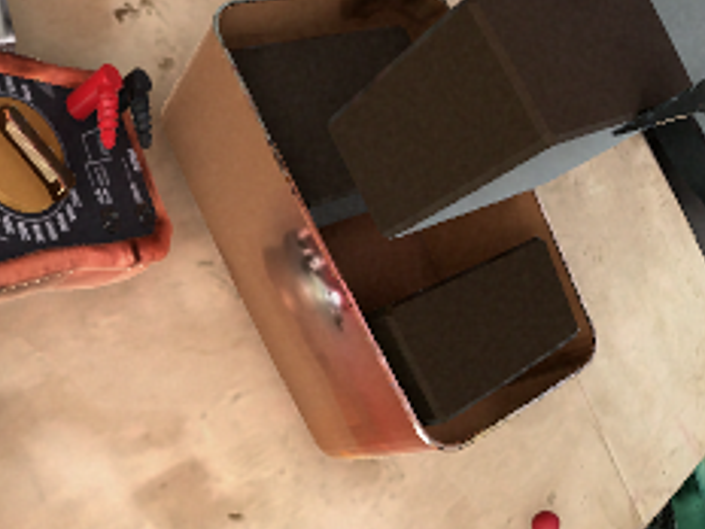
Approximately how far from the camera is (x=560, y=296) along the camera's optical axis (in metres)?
0.30

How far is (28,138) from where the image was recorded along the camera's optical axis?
0.21m

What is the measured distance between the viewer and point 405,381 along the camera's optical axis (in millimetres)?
257

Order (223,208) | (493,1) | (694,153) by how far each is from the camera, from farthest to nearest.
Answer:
(694,153), (223,208), (493,1)

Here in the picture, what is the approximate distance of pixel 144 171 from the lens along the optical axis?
0.27m

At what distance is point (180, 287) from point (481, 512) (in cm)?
18.6

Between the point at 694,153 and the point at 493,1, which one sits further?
the point at 694,153

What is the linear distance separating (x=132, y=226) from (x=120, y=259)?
0.069 ft

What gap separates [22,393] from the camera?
0.26 metres

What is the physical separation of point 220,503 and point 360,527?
67mm

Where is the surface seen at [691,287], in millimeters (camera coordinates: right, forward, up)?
(251, 496, -24)

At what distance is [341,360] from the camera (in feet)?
0.89

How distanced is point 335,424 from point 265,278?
6.7 centimetres

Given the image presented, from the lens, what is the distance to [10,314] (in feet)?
0.87

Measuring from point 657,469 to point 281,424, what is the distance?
258 millimetres

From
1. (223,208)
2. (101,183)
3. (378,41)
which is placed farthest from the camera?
(378,41)

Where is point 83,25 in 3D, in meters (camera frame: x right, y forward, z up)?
(-0.130, 0.313, 0.110)

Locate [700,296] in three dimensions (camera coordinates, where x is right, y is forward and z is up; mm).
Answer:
(260, 499, -31)

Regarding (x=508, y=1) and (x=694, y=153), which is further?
(x=694, y=153)

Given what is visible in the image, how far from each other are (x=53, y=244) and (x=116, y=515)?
0.381ft

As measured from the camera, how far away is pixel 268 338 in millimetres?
312

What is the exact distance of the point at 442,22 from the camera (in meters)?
0.19
